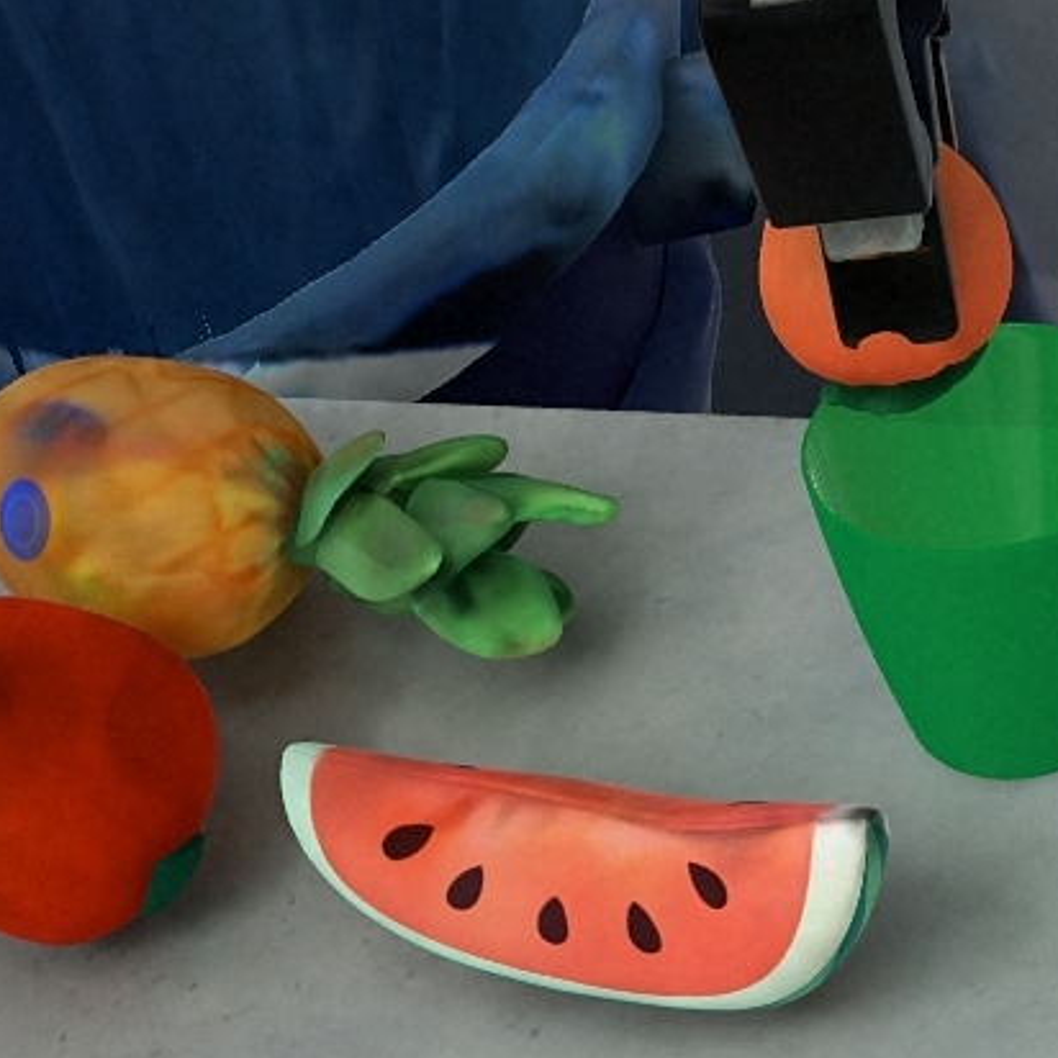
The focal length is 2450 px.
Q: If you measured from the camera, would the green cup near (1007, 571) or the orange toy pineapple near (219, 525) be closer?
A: The green cup
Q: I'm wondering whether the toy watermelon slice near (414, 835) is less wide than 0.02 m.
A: No
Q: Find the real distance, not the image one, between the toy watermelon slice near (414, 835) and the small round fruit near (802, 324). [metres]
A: About 0.135 m
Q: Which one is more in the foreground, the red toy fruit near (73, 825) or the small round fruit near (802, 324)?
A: The small round fruit
